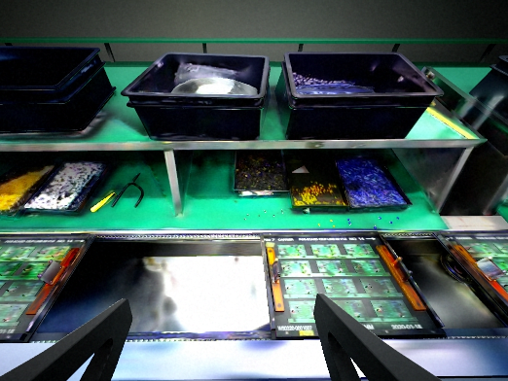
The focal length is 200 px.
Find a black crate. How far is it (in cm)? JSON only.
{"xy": [246, 124], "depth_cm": 44.7}
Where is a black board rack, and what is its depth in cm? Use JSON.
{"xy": [270, 242], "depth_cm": 51.0}
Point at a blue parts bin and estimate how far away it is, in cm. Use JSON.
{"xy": [369, 175], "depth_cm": 64.2}
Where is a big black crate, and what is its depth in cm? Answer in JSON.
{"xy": [389, 103], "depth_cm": 42.1}
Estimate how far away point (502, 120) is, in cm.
52.9
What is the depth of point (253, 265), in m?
0.581
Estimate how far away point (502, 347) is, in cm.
34.5
